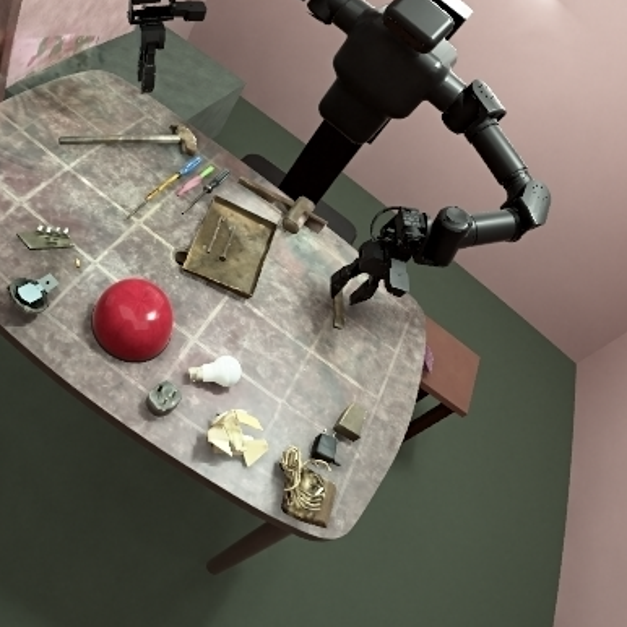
Could you tell me whether the metal tray at pixel (x=246, y=236) would fit into a gap 0.08 meters wide? Format: JSON Answer: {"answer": false}
whats closer to the camera the red dome at pixel (x=145, y=317) or the metal tray at pixel (x=246, y=236)
Format: JSON Answer: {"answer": "red dome"}
What is the Euclidean distance between the red dome at pixel (x=145, y=317) and the metal tray at pixel (x=246, y=236)? (Unit: m) Format: JSON Answer: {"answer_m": 0.401}
